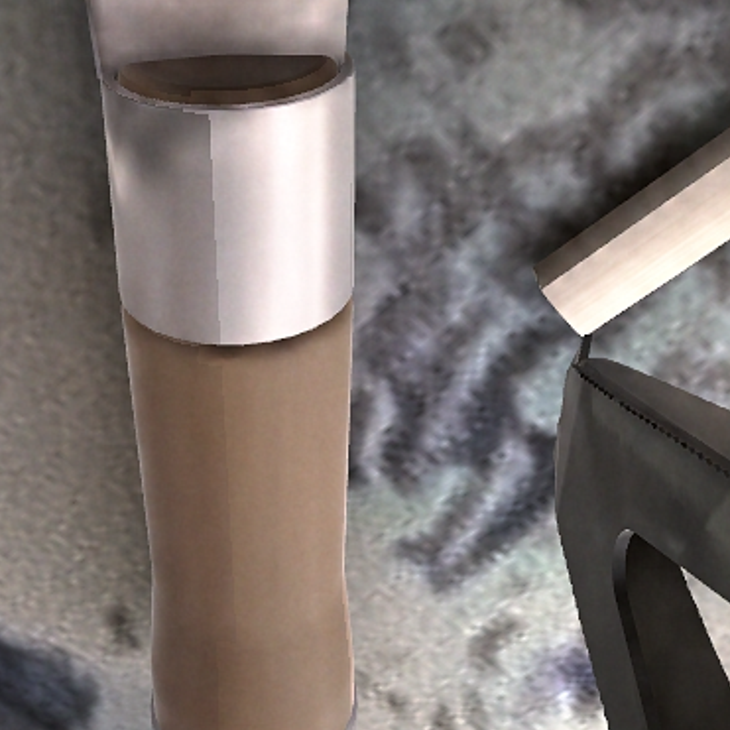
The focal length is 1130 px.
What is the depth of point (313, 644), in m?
0.18
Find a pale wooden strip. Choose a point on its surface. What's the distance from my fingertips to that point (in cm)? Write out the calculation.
Where the fingertips would meet: pixel (184, 422), depth ≈ 11.0 cm
Pale wooden strip: pixel (721, 189), depth ≈ 15.8 cm
Forward = object depth - fingertip depth = 15.8 - 11.0 = 4.8 cm
Right of the fingertips ≈ 7.3 cm
Down from the fingertips ≈ -3.1 cm
Distance = sqrt(forward^2 + right^2 + down^2) = sqrt(4.8^2 + 7.3^2 + (-3.1)^2) = 9.3 cm
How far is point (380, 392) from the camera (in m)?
0.19
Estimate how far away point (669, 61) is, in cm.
15.5
